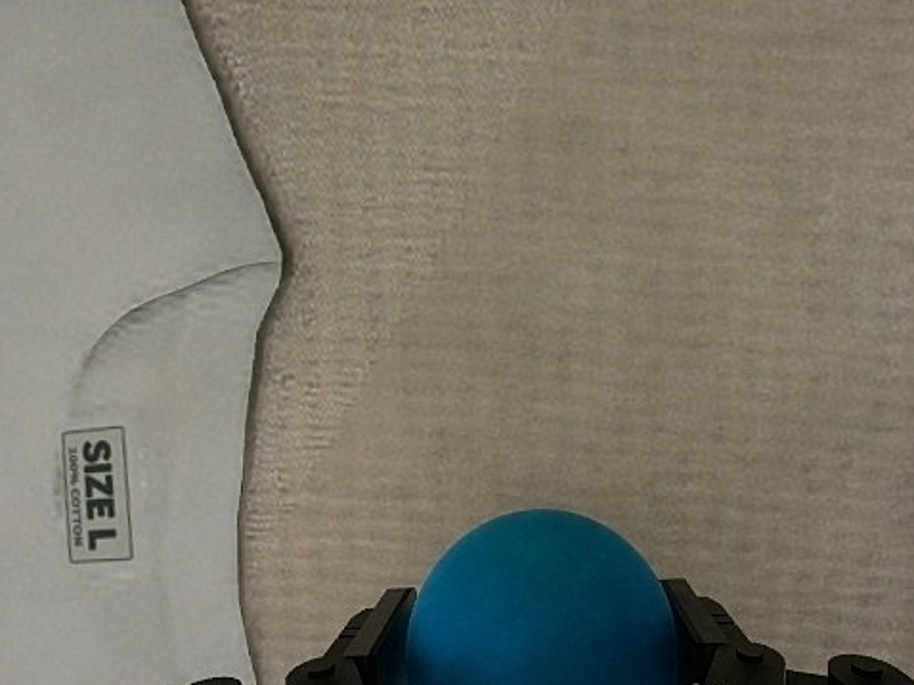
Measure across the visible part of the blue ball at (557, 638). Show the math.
Real size ~ 5.7 cm
Opposite edges: (407, 638), (676, 638)
Apparent size = 676 - 407 = 269 px
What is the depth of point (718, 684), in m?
0.094
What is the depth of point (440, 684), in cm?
10.9
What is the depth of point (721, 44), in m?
0.188
